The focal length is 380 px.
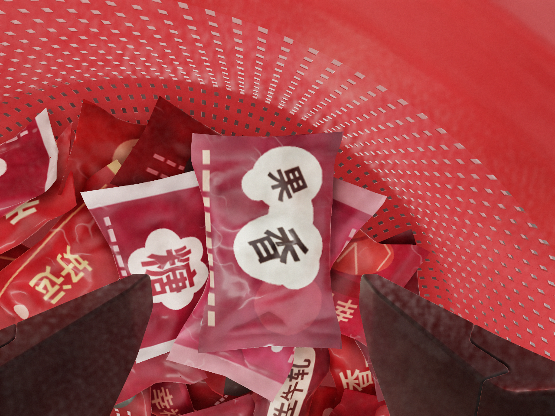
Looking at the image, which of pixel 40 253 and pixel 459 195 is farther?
pixel 40 253

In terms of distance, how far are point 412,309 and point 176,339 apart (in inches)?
4.18

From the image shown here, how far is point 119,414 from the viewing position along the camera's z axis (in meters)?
0.181

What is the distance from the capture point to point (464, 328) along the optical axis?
6.5 centimetres

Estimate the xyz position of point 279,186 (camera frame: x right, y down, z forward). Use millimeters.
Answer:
(1, -7, 128)

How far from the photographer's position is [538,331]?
5.00 inches

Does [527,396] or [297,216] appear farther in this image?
[297,216]

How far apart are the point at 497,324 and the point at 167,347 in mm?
133

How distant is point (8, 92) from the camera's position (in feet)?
0.471

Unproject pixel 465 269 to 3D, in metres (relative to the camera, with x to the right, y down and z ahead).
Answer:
(0.075, 0.025, 0.153)

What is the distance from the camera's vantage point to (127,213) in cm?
13.6

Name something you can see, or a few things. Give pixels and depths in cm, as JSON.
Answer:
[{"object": "sweet", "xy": [29, 181], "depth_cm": 14.2}]

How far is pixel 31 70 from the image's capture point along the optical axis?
0.428 feet

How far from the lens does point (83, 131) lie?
14.5 cm

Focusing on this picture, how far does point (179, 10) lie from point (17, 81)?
0.089 m

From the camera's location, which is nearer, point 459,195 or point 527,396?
point 527,396

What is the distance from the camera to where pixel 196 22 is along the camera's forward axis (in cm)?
8.9

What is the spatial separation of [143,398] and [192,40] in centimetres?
15.7
